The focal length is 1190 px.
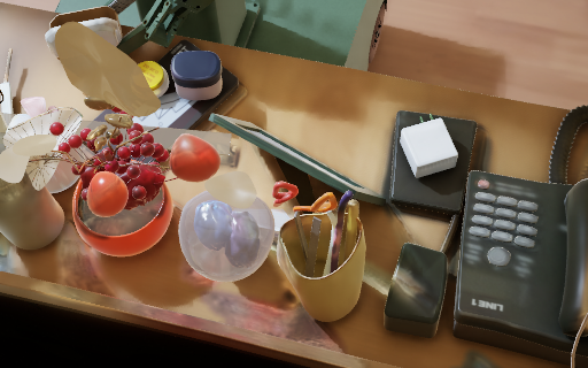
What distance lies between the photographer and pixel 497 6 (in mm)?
2539

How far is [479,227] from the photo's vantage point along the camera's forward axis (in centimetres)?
135.0

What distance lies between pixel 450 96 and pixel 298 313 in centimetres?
34.6

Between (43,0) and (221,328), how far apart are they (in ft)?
4.76

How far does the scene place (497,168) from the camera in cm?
144.2

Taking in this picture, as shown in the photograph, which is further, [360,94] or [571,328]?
[360,94]

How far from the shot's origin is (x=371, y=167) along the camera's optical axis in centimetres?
144.9

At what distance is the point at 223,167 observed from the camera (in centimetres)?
145.6

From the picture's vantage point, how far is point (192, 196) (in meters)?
1.44

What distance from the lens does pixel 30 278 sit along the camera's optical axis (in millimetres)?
1368

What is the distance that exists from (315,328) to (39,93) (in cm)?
47.3

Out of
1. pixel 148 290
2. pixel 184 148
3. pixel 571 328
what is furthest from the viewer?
pixel 148 290

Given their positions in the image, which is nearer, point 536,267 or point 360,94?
point 536,267

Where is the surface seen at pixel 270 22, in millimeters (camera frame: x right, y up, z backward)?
(-42, 290, -2144)

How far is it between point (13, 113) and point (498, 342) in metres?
0.66

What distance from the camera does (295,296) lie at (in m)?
1.37

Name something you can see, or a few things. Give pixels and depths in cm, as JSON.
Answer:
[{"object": "white charger plug", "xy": [431, 154], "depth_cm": 140.2}, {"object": "black desk telephone", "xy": [505, 273], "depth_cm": 131.5}, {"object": "dark rounded block", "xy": [419, 304], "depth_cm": 131.2}]

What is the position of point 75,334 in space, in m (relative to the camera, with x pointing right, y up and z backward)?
(-0.275, -0.188, -1.497)
